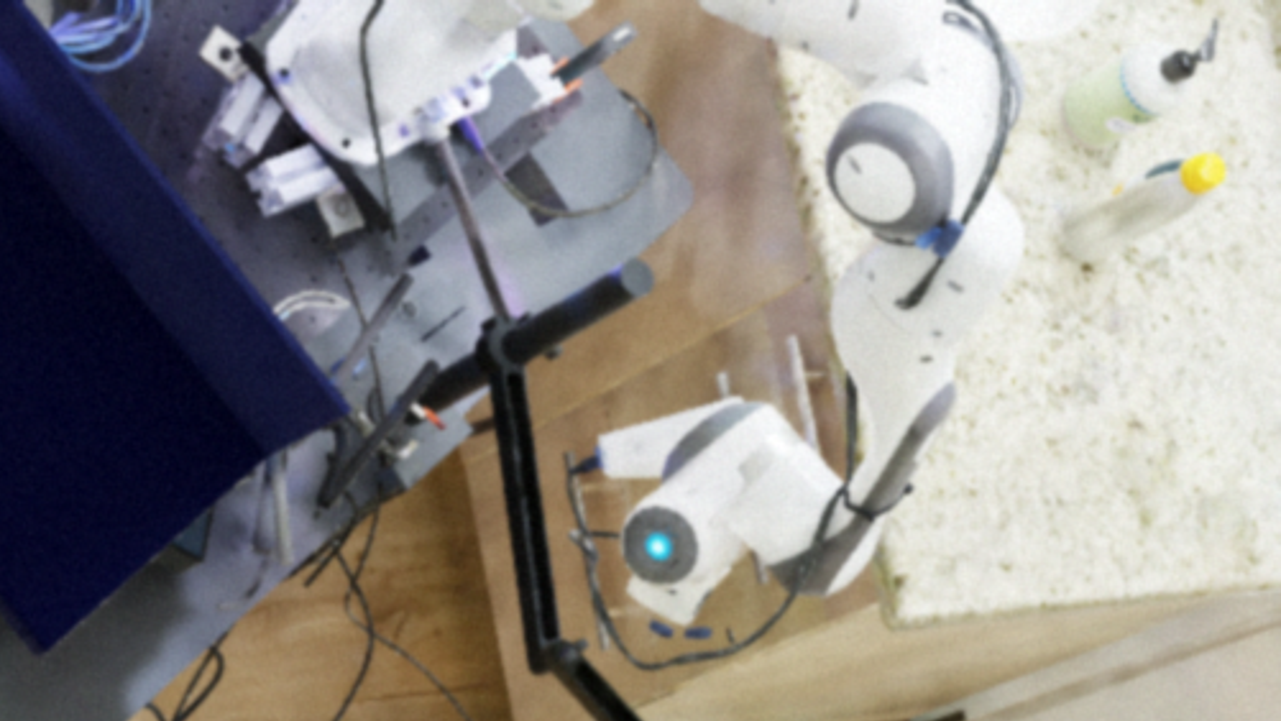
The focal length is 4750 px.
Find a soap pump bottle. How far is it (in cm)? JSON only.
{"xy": [1123, 85], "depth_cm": 426.9}
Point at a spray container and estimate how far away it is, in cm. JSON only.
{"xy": [1121, 221], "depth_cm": 425.2}
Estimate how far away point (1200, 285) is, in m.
4.384
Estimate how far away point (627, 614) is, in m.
4.613
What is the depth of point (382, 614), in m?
4.892
